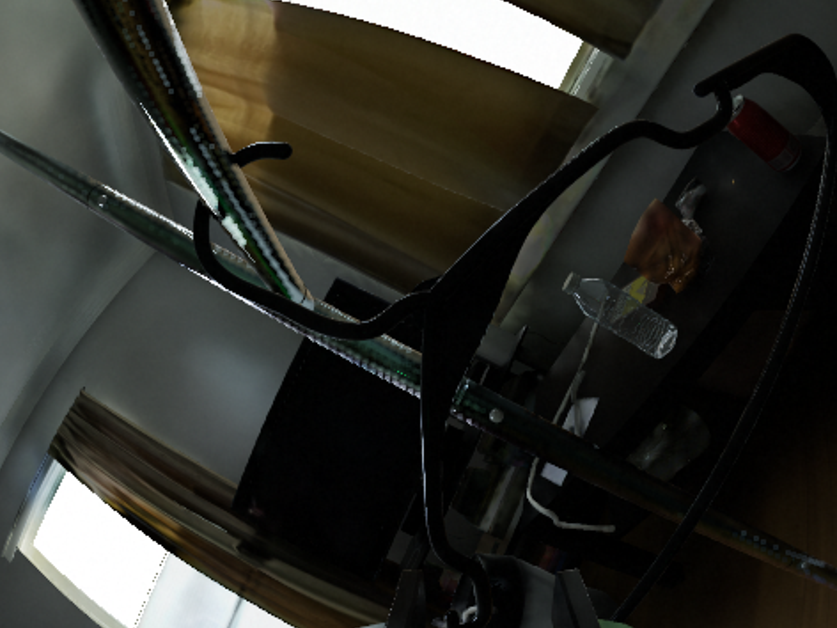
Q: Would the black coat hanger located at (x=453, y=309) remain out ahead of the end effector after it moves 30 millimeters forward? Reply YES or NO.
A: NO
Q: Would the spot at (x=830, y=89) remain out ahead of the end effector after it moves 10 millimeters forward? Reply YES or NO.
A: YES
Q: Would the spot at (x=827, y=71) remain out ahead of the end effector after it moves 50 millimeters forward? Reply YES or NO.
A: NO
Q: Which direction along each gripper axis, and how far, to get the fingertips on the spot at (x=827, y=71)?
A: right: 17.2 centimeters, up: 22.3 centimeters and forward: 2.6 centimeters
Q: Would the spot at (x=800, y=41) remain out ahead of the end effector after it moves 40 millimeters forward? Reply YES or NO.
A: NO
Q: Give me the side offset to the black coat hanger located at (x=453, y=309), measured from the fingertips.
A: left: 1.1 centimeters
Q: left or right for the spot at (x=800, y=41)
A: right
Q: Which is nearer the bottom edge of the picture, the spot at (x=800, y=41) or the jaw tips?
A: the jaw tips
